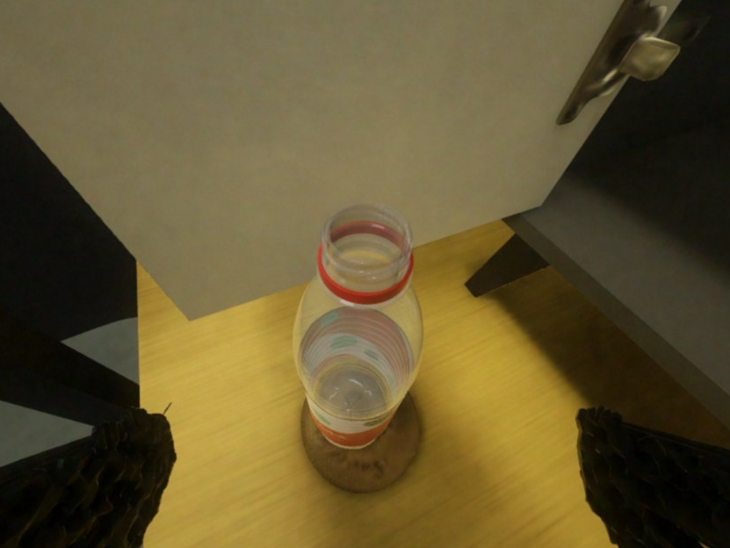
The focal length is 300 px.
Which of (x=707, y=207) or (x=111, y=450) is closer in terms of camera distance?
(x=111, y=450)

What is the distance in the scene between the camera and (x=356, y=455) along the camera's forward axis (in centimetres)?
25.1

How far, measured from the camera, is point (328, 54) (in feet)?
0.305

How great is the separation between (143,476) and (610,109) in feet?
1.074

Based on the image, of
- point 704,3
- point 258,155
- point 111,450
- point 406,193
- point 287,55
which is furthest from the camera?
point 704,3

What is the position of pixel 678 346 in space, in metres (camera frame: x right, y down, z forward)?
(0.169, 0.038, 0.187)

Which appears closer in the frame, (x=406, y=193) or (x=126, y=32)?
(x=126, y=32)

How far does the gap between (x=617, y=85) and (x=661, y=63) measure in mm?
22

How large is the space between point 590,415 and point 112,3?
142 mm

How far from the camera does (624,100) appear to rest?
9.27 inches

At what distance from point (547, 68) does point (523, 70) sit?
1.5cm

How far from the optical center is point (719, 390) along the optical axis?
17.6 cm

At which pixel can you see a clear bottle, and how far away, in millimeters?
[371,269], 80 millimeters

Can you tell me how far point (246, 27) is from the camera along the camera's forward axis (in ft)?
0.255

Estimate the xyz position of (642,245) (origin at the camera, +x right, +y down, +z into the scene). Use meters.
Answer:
(0.190, -0.022, 0.231)

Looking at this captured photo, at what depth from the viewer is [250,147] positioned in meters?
0.104

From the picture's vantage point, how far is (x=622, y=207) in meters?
0.254

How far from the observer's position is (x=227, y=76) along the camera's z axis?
0.084m
